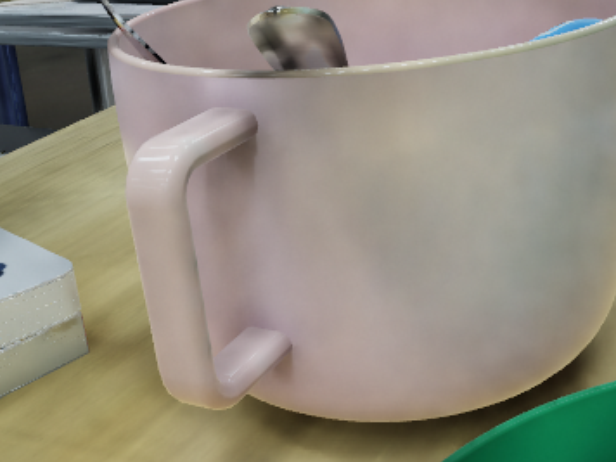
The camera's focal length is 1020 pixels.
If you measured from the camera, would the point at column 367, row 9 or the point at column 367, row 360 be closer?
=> point at column 367, row 360
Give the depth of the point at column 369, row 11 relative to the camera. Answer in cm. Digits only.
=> 30.5
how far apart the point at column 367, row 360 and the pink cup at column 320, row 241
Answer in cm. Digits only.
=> 3.0
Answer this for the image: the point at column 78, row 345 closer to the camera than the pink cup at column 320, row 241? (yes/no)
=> No
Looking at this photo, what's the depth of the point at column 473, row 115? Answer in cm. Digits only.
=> 19.1
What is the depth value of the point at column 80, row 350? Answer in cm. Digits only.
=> 28.3
